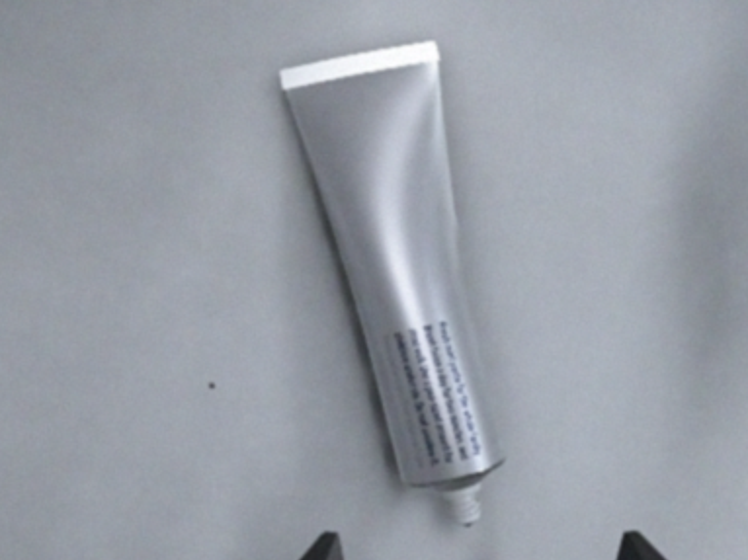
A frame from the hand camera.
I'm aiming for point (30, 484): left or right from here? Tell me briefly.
From what I can see, left.
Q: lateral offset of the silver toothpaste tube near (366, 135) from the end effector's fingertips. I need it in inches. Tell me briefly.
Close to 1.3 inches to the left.
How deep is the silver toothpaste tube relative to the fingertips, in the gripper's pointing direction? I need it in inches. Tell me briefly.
About 4.3 inches along the axis.
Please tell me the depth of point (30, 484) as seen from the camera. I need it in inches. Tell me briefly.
About 7.4 inches.
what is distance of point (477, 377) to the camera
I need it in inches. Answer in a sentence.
That's 7.3 inches.
